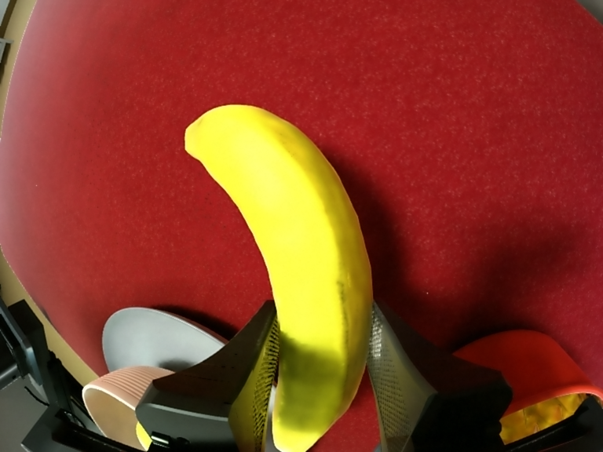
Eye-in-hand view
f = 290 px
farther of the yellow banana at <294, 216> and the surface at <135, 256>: the surface at <135, 256>
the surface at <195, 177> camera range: 179 millimetres
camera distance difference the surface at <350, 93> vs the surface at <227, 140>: 57 millimetres
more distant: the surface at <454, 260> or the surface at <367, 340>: the surface at <454, 260>
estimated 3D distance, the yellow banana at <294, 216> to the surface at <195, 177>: 122 millimetres
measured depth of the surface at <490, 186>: 136 millimetres
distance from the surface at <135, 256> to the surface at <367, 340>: 199 millimetres
